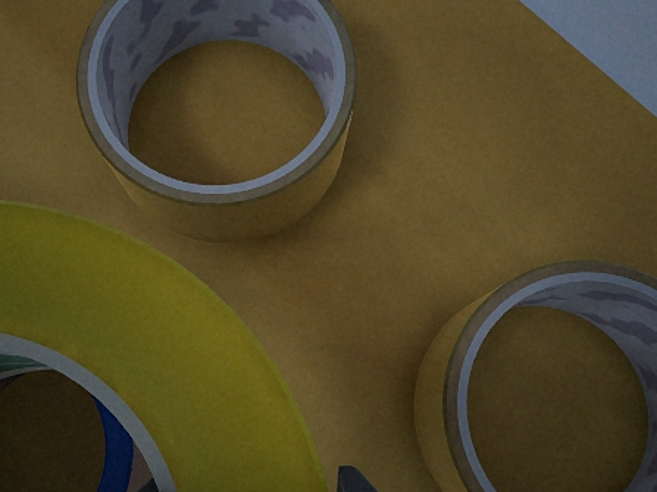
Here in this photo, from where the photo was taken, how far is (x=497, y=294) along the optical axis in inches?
7.99

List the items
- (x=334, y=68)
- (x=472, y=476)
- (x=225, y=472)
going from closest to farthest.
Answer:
(x=225, y=472)
(x=472, y=476)
(x=334, y=68)

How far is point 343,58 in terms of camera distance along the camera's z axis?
0.719 ft

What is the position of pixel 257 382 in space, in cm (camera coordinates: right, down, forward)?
(-1.2, 2.3, 11.0)

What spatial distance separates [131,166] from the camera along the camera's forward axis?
205 mm

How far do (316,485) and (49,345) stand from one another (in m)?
0.051

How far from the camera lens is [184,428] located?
0.107 m

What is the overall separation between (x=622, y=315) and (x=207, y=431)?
0.169 m

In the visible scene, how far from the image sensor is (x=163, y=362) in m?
0.110

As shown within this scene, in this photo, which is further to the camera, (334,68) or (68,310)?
(334,68)

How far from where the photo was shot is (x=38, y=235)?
0.374ft

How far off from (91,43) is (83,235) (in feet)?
0.404

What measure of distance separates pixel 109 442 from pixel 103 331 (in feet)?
0.261

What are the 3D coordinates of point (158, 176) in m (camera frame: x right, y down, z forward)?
(-0.053, -0.021, 0.205)

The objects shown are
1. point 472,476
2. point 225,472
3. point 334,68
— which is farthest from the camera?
point 334,68

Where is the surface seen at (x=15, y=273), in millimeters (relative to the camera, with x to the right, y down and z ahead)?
(-54, 5, 112)

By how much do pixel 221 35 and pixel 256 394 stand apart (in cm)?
19.1

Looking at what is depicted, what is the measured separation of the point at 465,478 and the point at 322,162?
0.103 metres

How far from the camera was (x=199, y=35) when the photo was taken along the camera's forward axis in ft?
0.858

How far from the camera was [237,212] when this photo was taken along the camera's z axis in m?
0.212

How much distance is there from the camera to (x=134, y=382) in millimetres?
109

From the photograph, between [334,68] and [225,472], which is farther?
[334,68]

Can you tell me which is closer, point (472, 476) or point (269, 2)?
point (472, 476)
